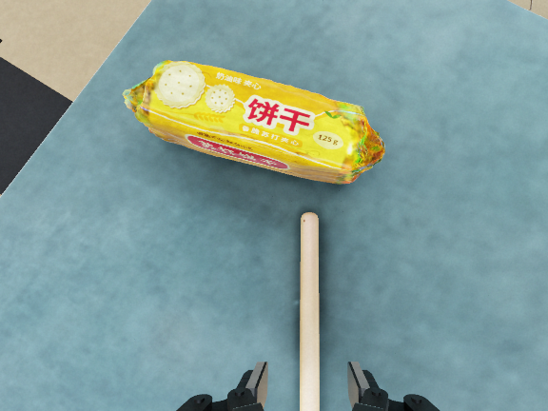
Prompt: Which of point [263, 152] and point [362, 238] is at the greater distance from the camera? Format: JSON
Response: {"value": "point [362, 238]"}

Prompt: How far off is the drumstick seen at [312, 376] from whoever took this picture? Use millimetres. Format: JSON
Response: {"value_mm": 203}

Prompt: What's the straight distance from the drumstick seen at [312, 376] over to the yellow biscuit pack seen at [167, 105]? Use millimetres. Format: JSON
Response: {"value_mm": 227}

